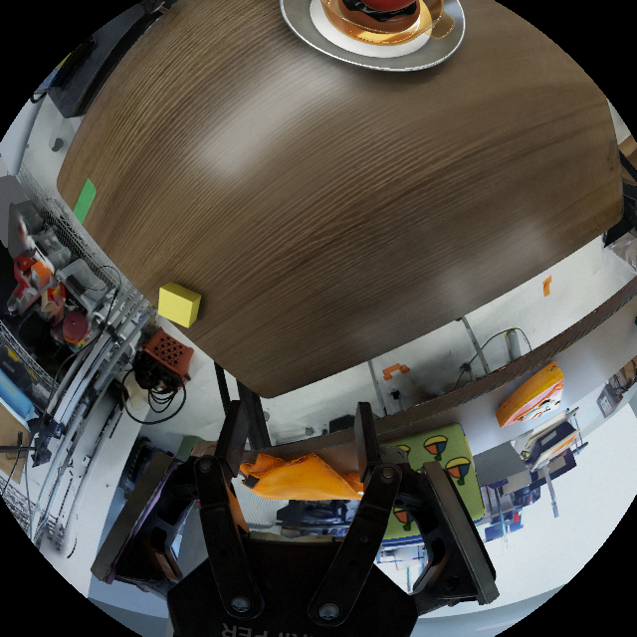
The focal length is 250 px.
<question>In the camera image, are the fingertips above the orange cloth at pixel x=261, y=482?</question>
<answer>yes</answer>
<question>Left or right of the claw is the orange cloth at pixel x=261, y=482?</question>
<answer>left</answer>
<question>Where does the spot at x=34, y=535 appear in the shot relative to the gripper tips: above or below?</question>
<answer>below</answer>
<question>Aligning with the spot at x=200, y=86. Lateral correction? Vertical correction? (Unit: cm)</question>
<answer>left by 8.8 centimeters, then up by 21.3 centimeters</answer>
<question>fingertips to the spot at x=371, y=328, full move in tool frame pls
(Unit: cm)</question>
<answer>right by 6.9 centimeters, then down by 3.6 centimeters, then forward by 14.3 centimeters</answer>
